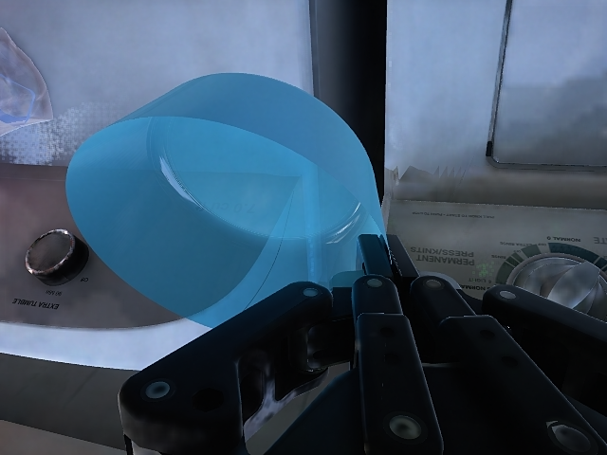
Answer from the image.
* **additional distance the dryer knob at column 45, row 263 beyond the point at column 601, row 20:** 93 millimeters
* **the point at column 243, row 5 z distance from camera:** 371 millimeters
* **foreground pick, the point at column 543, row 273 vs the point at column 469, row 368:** the point at column 469, row 368
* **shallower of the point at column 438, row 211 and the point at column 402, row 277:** the point at column 402, row 277
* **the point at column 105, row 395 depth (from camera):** 638 millimeters
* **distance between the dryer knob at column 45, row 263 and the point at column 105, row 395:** 316 millimeters
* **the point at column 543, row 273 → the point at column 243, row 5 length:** 313 millimeters
